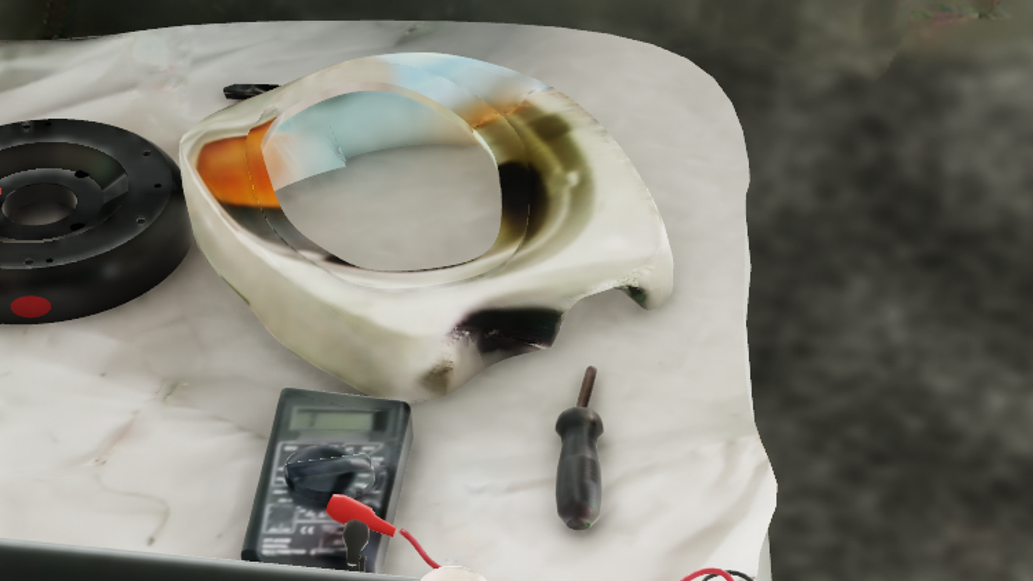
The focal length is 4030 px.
If I'm looking through this camera, how far away is the black screwdriver?
(A) 2.1 m
(B) 3.2 m
(C) 1.3 m
(D) 0.8 m
A
Edge to edge, how wide is the cream ring-shaped housing? No need to be exact.
0.2 m
